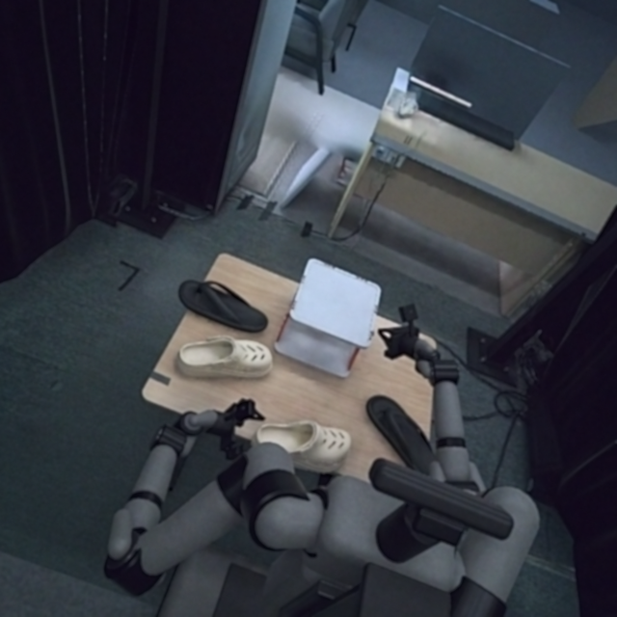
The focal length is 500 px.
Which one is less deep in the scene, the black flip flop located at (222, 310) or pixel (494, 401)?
the black flip flop located at (222, 310)

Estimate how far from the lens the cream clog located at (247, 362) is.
1.36 m

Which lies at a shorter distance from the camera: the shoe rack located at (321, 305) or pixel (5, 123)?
the shoe rack located at (321, 305)

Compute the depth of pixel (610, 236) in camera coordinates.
2.07 m

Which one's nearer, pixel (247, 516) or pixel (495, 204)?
pixel (247, 516)

